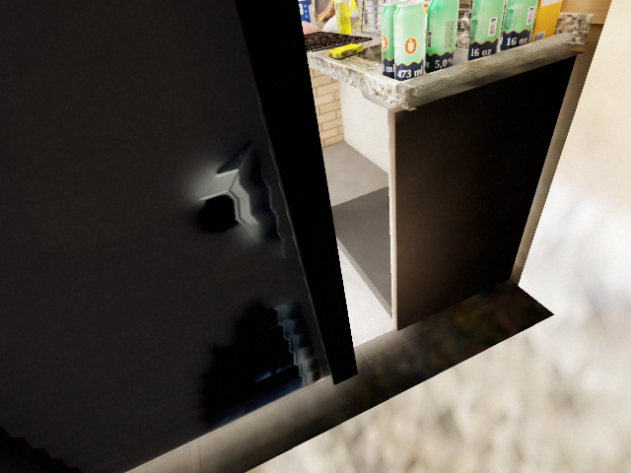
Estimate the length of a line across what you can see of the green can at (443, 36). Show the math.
Physical size: about 6.5 cm
Opposite edges: (426, 36), (456, 37)
Size in the image = sqrt((456 - 426)^2 + (37 - 36)^2) = 30 px
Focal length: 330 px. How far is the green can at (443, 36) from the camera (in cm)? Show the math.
Depth = focal length * physical size / size in the image = 330 * 6.5 / 30 = 71.5 cm
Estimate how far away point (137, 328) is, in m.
0.73
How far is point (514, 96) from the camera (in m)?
0.83
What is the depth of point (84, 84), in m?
0.46
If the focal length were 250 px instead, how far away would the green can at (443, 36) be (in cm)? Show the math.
Depth = focal length * physical size / size in the image = 250 * 6.5 / 30 = 54.2 cm
